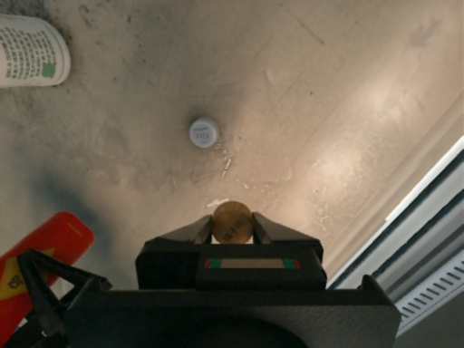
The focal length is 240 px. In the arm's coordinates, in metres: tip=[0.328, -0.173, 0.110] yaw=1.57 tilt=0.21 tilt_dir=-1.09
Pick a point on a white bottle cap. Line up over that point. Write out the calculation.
White bottle cap: pixel (210, 133)
Where the gripper would land: (250, 164)
Offset right in the picture ≈ -0.042 m
Offset up in the picture ≈ 0.039 m
Picture right, in the arm's axes = (cos(yaw), sin(yaw)) = (cos(1.57), sin(1.57)) = (0.001, 1.000)
Picture up, in the arm's axes = (-sin(yaw), cos(yaw)) = (-1.000, 0.001)
Move = offset right · picture right + offset up · picture up = -0.042 · (0.001, 1.000) + 0.039 · (-1.000, 0.001) = (-0.039, -0.042) m
Target = tip + move = (0.328, -0.173) + (-0.039, -0.042) = (0.289, -0.215) m
Length of the move = √((-0.039)² + (-0.042)²) = 0.057 m
Lined up to begin with (within 0.02 m)? 0.057 ≥ 0.02, so no
